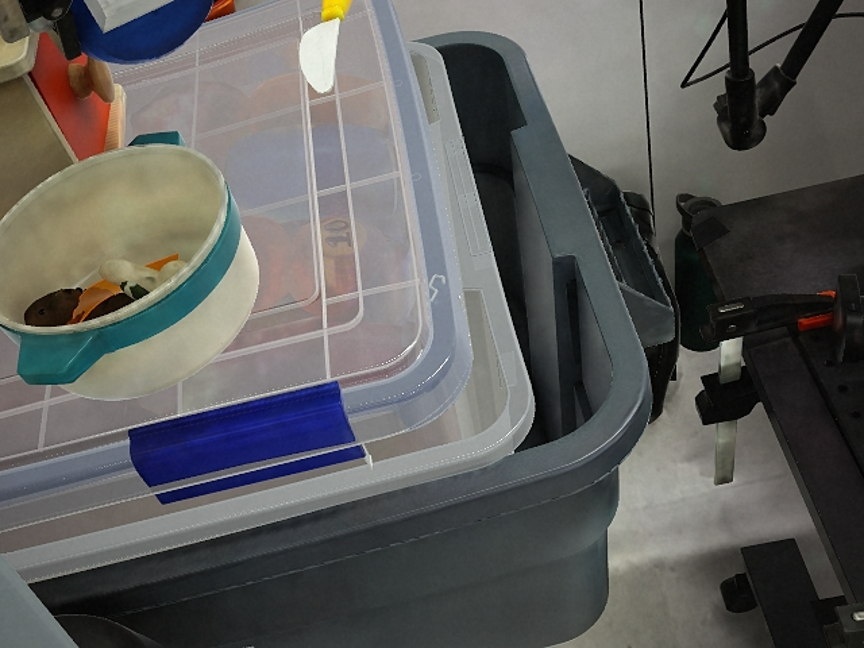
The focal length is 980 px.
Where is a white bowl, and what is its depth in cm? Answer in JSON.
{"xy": [158, 182], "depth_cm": 51.0}
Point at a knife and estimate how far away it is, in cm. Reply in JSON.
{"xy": [313, 46], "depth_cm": 63.1}
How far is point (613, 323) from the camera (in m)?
0.521
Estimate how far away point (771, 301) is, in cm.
74.6
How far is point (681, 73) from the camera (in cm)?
144.2
